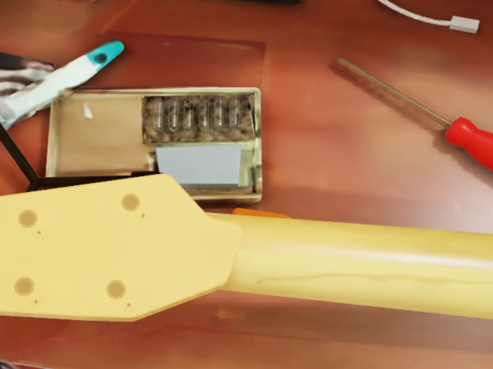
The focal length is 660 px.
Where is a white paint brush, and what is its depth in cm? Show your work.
Pixel: (64, 80)
Endpoints: (1, 115), (124, 48)
Size in pixels = √((124 − 1)² + (115 − 48)²) = 140 px
Real size ≈ 10.7 cm
Distance from the camera = focal length × real size ÷ size in pixels = 660 × 10.7 ÷ 140 = 50.4 cm
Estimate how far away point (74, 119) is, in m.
0.494
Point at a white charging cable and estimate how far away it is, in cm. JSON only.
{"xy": [456, 25], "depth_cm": 49.1}
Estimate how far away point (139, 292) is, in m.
0.329
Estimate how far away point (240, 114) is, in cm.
47.7
